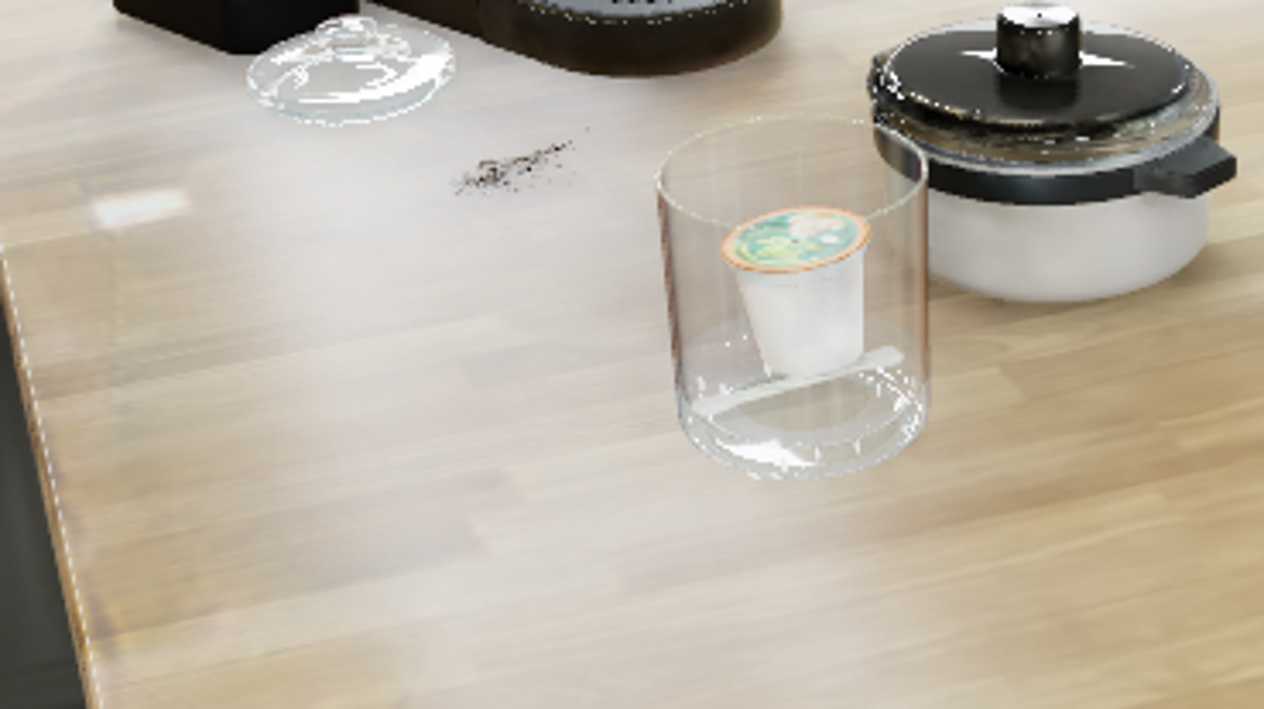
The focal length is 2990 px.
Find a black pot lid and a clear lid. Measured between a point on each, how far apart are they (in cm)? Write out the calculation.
Black pot lid: at (1001, 101), depth: about 106.9 cm
Clear lid: at (399, 73), depth: about 130.2 cm
Difference across the image: about 21.7 cm
Depth difference = 130.2 - 106.9 = 23.3 cm
Straight-line distance = sqrt(difference across the image^2 + depth difference^2) = sqrt(21.7^2 + 23.3^2) = 31.8 cm
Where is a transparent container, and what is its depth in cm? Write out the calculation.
Pixel: (782, 357)
Edges: (791, 117), (791, 479)
Span in the image = 479 - 117 = 362 px
Actual span: about 12.6 cm
Distance from the camera = focal length * actual span / span in the image = 2990 * 12.6 / 362 = 104.1 cm
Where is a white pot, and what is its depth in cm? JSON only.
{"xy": [974, 248], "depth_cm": 107.6}
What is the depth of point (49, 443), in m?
1.055
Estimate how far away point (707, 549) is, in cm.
95.1
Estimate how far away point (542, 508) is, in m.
0.983
